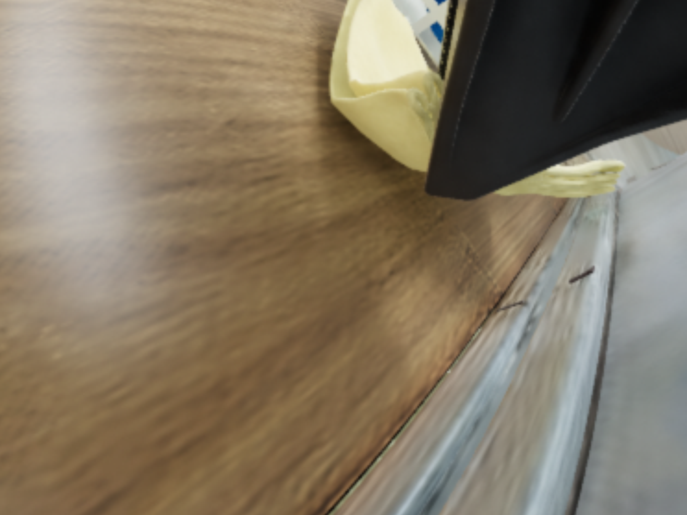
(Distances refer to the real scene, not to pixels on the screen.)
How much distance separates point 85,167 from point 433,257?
0.10 meters

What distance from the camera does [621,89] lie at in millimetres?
75

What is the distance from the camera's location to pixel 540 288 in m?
0.16

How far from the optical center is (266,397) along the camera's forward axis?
0.08 metres

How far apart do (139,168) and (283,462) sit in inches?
2.19

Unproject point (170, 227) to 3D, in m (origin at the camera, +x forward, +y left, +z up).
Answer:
(0.078, 0.030, 0.005)

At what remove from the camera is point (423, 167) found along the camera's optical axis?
0.13m

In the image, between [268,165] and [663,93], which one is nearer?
[663,93]

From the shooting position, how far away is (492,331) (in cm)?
13.4

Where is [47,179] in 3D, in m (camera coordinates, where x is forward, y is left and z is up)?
(0.063, 0.046, 0.011)

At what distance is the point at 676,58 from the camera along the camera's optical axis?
0.07 m

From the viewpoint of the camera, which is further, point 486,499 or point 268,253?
point 268,253

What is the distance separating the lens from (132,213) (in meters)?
0.07

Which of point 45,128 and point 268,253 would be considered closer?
point 45,128

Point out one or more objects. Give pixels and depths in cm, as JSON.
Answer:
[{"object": "yellow cloth", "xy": [399, 115], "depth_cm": 11.1}]

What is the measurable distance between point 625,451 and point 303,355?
0.06 metres

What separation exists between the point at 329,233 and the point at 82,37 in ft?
0.22

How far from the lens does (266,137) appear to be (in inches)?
4.13
